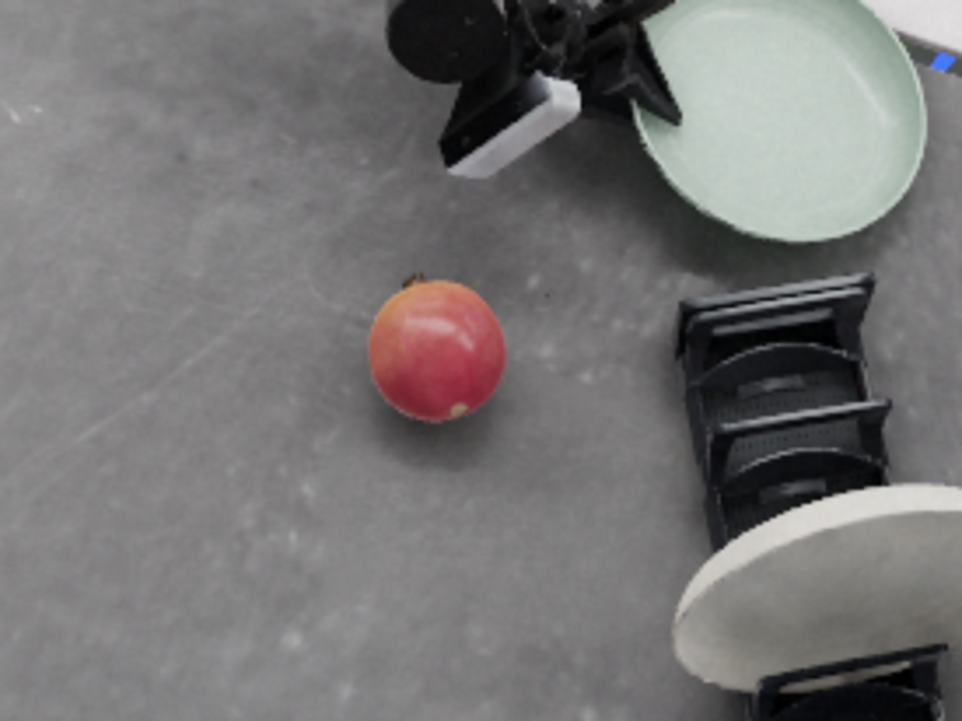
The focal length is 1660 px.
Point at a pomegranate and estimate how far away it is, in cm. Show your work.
Position in the image: (463, 355)
Edge pixels: (418, 419), (455, 284)
Size in the image = √((455 − 418)² + (419 − 284)²) = 140 px
Real size ≈ 7.8 cm
Distance = focal length × real size ÷ size in the image = 1660 × 7.8 ÷ 140 = 92.5 cm
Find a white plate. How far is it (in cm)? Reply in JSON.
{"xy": [841, 589], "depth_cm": 90.0}
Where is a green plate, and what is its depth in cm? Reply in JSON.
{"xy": [806, 57], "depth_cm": 107.1}
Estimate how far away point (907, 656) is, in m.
0.879
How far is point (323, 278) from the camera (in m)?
1.000
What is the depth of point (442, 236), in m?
1.015
